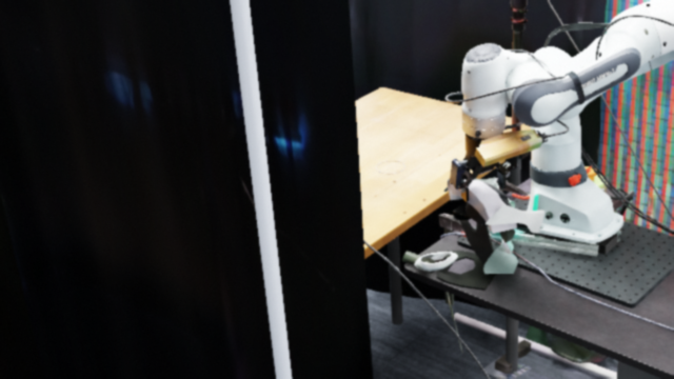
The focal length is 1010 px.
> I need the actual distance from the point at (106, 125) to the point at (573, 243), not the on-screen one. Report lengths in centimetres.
The point at (573, 243) lies at a distance from the point at (106, 125) of about 106 centimeters.
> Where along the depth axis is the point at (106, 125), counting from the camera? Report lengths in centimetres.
Measured from the camera, the point at (106, 125) is 211 centimeters away.
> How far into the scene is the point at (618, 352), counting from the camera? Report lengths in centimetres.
In camera coordinates, the point at (618, 352) has a depth of 197 centimeters.
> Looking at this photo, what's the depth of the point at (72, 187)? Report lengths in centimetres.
Along the camera's viewing axis, the point at (72, 187) is 229 centimeters out.
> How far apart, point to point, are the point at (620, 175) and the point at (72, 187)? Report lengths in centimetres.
The direct distance between the point at (620, 175) and the point at (72, 187) works out to 169 centimeters.
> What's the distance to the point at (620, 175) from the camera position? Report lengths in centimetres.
The estimated depth of the point at (620, 175) from the camera is 311 centimeters.
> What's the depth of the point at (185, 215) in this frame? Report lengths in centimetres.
The camera is separated from the point at (185, 215) by 204 centimeters.
